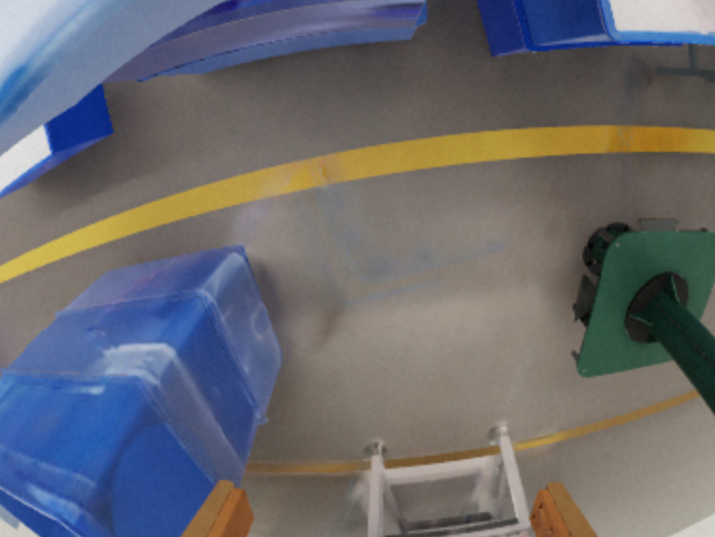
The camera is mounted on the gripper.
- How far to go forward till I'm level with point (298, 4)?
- It's 30.5 cm.
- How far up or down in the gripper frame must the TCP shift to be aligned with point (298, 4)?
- 30.3 cm up in the wrist view.
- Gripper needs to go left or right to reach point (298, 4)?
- It's left for point (298, 4).
